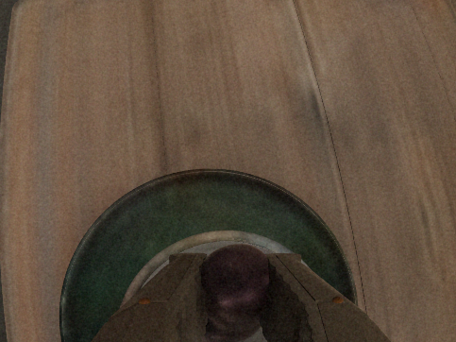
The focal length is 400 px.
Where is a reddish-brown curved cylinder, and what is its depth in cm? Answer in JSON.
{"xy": [237, 285], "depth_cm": 11.9}
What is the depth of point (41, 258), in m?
0.295
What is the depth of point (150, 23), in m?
0.377
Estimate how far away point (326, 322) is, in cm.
9.2
